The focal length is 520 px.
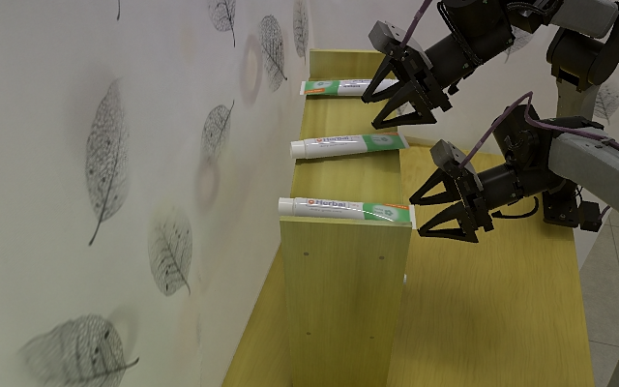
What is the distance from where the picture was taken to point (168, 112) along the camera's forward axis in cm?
55.7

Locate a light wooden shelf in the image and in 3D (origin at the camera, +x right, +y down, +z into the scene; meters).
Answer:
(337, 298), at (0.036, 0.138, 0.682)

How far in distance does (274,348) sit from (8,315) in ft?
1.946

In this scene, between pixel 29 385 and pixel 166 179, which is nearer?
pixel 29 385

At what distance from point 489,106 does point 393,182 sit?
640 millimetres

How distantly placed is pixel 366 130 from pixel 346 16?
0.492 meters

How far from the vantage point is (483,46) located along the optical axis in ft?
2.153

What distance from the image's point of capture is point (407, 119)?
0.699m

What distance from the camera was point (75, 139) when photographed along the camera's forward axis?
1.304ft

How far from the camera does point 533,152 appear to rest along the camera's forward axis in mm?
667

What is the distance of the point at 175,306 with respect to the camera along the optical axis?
637 mm

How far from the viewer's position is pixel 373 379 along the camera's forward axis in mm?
817

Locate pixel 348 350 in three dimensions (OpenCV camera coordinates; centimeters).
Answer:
(5.8, 23.2, 76.6)

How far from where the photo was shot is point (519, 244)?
3.577 feet

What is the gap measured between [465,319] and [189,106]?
2.118 feet

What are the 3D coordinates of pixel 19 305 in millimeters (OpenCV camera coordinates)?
(-215, 83, 385)

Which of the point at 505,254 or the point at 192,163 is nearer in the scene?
the point at 192,163
